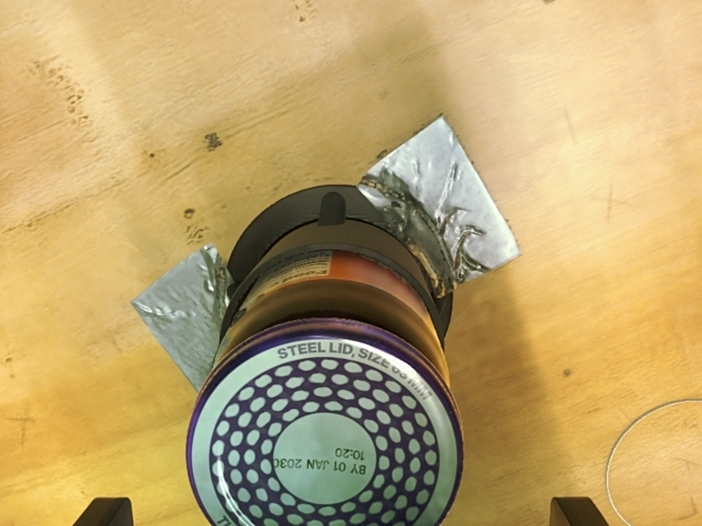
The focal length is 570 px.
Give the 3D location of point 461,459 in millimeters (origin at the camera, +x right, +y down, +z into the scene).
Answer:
(26, 46, 134)

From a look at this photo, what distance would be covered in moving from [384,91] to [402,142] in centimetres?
2.3

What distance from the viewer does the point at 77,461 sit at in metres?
0.284

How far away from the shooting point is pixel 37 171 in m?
0.251

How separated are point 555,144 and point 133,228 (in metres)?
0.191

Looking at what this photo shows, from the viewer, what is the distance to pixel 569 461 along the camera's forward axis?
0.285 metres

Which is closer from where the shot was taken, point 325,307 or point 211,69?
point 325,307

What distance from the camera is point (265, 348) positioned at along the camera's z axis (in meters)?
0.127

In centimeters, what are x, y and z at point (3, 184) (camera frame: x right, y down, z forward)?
(-15.4, -3.5, 25.2)

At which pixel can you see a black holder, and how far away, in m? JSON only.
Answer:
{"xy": [315, 228], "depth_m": 0.225}

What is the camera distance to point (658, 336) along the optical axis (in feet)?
0.886

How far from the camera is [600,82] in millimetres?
243

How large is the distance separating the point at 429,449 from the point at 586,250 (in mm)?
163

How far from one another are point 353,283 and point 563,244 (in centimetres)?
13.9

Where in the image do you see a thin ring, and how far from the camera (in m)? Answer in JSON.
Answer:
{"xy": [671, 403], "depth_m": 0.276}

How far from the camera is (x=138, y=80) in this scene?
24.2 cm

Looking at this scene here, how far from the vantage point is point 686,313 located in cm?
26.7

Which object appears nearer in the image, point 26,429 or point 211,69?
point 211,69

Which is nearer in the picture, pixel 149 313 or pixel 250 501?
pixel 250 501
